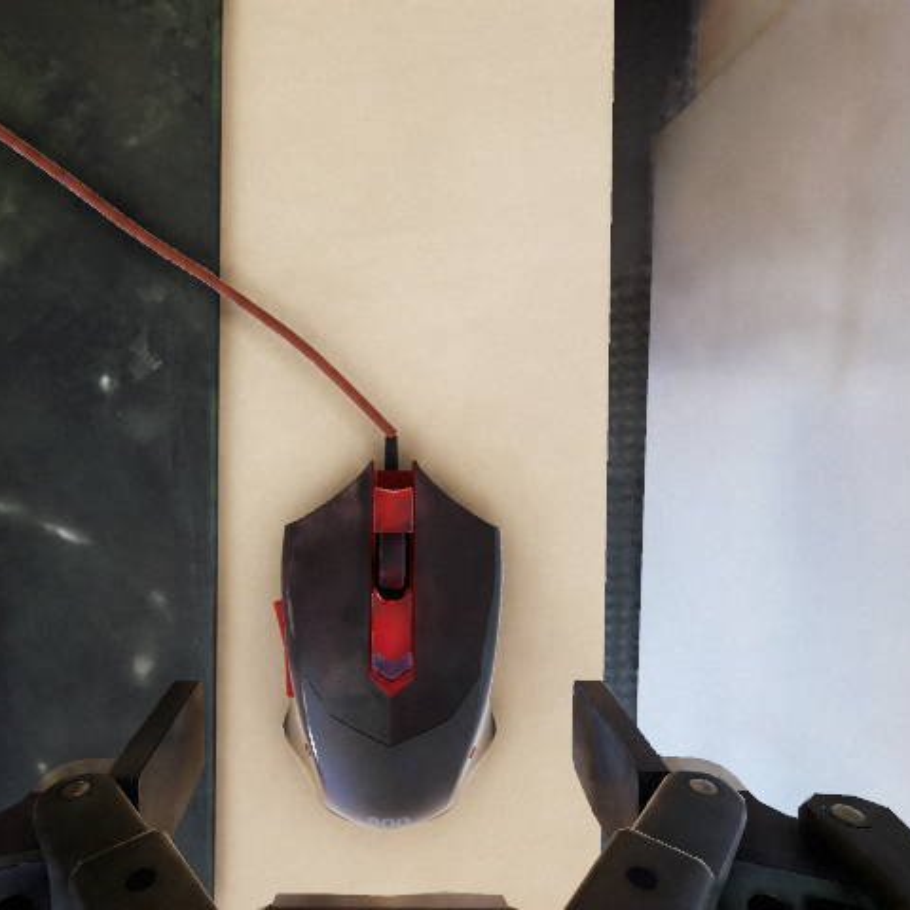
Work out how far the gripper fingertips are from point <105, 211>. In cm, please. Answer: Around 16.3 centimeters to point <105, 211>.
Work out how far the gripper fingertips are from point <325, 289>. In cm, please. Answer: Around 12.3 centimeters to point <325, 289>.
